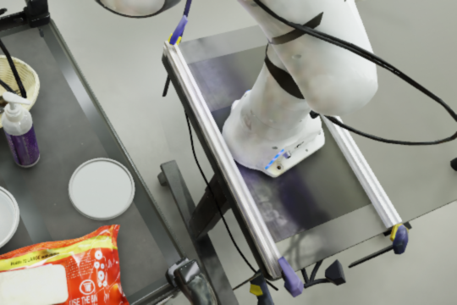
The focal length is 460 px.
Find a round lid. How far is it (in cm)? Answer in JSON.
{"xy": [103, 201], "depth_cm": 85.6}
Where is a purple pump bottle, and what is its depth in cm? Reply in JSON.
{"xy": [25, 130], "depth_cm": 74.4}
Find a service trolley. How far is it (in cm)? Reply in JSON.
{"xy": [184, 272], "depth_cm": 75.9}
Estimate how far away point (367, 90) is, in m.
0.608
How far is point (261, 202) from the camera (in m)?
0.929
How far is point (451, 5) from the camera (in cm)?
130.7
